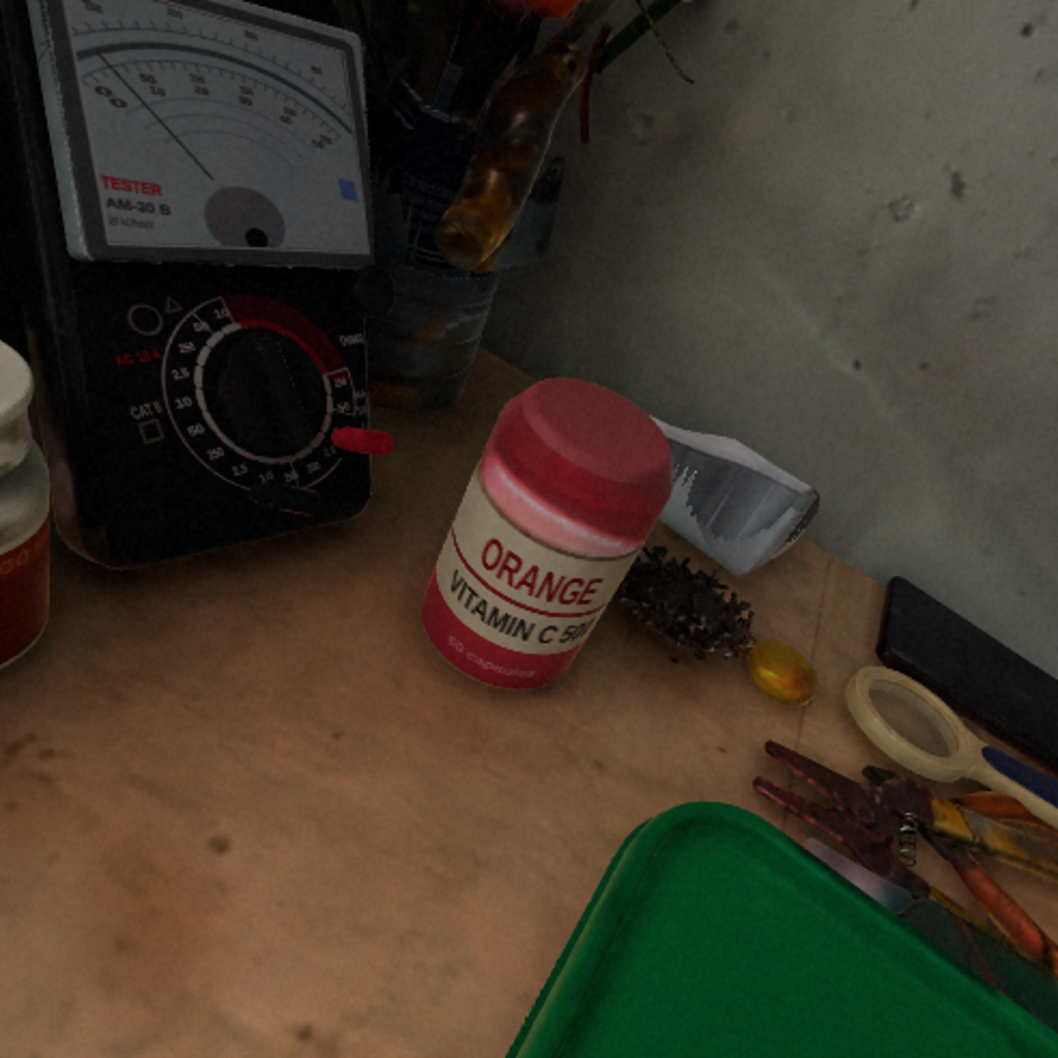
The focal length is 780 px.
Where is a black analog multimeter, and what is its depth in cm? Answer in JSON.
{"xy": [151, 164], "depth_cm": 21.4}
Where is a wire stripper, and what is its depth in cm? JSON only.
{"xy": [865, 835], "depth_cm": 29.5}
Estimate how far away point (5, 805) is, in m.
0.188
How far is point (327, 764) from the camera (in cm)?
23.2
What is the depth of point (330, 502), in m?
0.283
